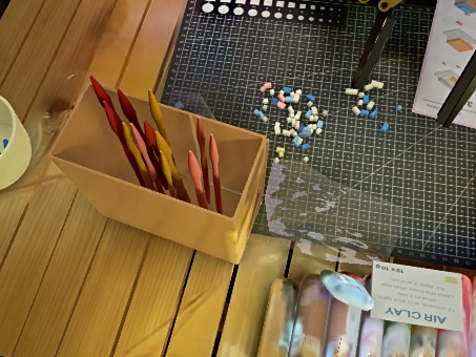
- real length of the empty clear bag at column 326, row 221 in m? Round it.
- 0.13 m
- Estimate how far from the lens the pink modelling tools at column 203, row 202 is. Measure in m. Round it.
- 0.37 m
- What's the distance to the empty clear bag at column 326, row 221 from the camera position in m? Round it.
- 0.44 m
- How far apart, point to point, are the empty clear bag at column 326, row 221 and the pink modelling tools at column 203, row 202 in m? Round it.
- 0.13 m
